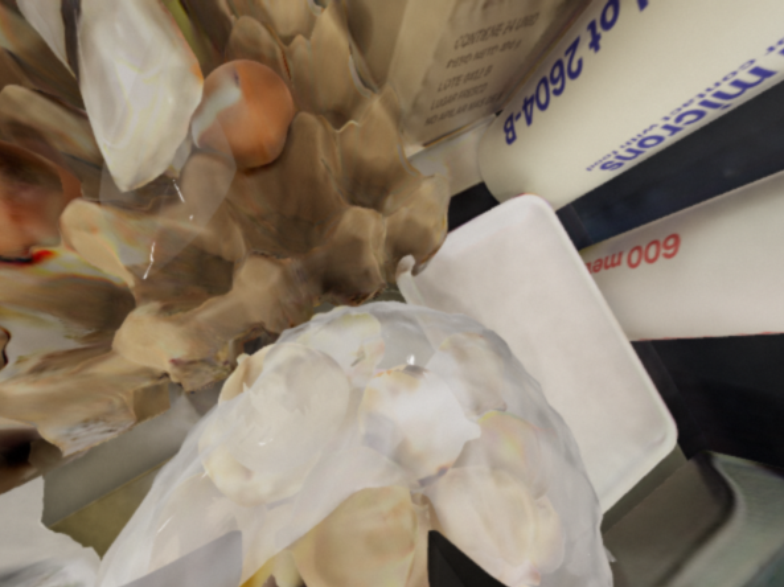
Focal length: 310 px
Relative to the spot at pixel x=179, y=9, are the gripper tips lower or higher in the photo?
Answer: lower
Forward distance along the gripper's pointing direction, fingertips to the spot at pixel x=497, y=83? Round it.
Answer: about 13 cm
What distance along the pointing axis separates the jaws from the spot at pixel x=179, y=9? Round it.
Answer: about 7 cm
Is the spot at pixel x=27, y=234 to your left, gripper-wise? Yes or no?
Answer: yes
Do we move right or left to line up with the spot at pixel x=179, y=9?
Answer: left
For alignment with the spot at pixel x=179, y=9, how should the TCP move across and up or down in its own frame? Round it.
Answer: left: 9 cm / up: 22 cm
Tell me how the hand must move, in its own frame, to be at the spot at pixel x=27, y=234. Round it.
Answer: left: 12 cm / up: 10 cm / forward: 2 cm
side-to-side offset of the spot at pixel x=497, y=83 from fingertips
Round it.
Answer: right: 10 cm
